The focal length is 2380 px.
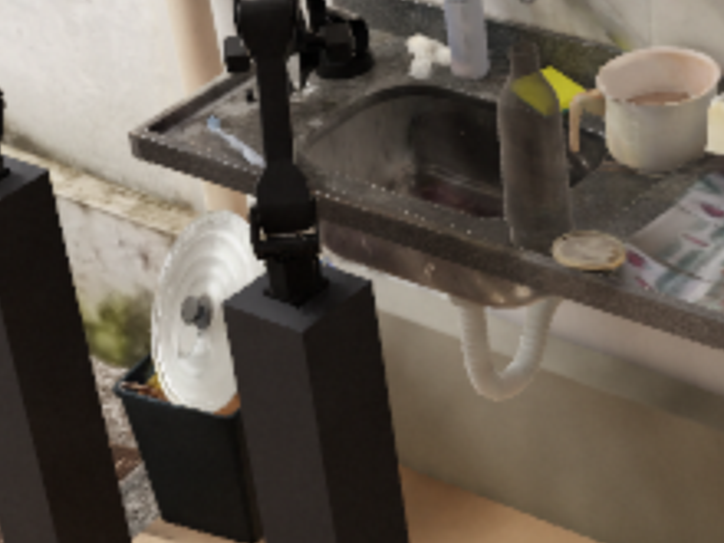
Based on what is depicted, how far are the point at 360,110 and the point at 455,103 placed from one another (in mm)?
143

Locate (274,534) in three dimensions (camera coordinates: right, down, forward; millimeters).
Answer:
(-120, 362, 3272)

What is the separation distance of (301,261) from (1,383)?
71.3 centimetres

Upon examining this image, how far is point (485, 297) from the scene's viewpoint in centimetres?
326.0

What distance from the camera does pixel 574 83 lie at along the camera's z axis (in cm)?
344.5

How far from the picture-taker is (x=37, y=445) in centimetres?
358.9

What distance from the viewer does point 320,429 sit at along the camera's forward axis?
309.2 centimetres

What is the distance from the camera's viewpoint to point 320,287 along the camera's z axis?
3.075 m

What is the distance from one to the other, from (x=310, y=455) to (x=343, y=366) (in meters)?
0.129

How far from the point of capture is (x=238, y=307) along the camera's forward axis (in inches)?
121.10

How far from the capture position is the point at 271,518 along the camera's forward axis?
325.8cm

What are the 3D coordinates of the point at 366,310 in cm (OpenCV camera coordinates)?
(0.7, 5.1, 310.2)

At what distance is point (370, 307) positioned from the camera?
310.5cm

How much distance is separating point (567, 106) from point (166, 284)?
940mm

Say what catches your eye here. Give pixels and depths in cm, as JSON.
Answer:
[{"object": "cream pot", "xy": [630, 93], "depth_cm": 332.4}]
